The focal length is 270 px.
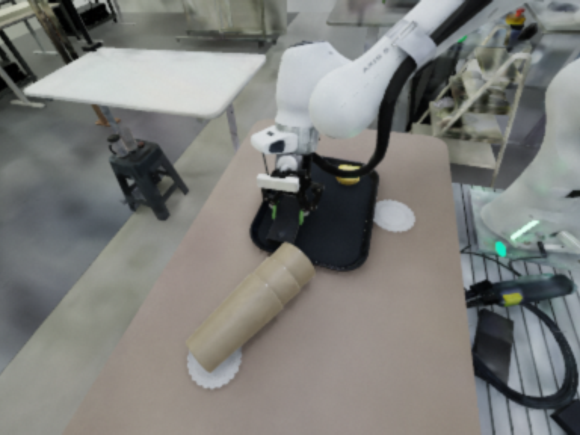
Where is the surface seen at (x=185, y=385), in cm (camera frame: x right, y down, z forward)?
(-18.2, 28.6, 43.4)

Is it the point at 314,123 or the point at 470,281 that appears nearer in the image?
the point at 314,123

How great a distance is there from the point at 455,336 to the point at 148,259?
5.320ft

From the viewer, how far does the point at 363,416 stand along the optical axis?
424 millimetres

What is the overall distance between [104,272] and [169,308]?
1.381 metres

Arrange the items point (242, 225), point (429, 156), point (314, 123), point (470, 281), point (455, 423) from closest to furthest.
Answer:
point (314, 123)
point (455, 423)
point (242, 225)
point (470, 281)
point (429, 156)

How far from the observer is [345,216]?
664mm

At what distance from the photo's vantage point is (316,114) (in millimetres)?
379

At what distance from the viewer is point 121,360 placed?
453 mm

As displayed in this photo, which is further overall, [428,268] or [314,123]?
[428,268]

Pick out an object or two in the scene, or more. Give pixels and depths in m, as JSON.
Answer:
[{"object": "dark rounded cylinder", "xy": [512, 295], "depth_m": 0.653}, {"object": "dark stool", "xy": [145, 180], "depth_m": 1.565}, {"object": "brown cup", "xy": [278, 277], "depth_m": 0.472}, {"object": "shelf rack", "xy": [484, 157], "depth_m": 1.845}]

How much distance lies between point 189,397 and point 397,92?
55.0 centimetres

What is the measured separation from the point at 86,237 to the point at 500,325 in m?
2.154

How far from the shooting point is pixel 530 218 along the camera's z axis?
70.9 cm

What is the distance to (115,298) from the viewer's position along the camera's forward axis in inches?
56.44

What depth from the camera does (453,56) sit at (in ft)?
5.652

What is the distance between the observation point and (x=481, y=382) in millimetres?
593

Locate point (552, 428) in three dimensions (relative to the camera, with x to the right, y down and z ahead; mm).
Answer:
(470, 384, 551)
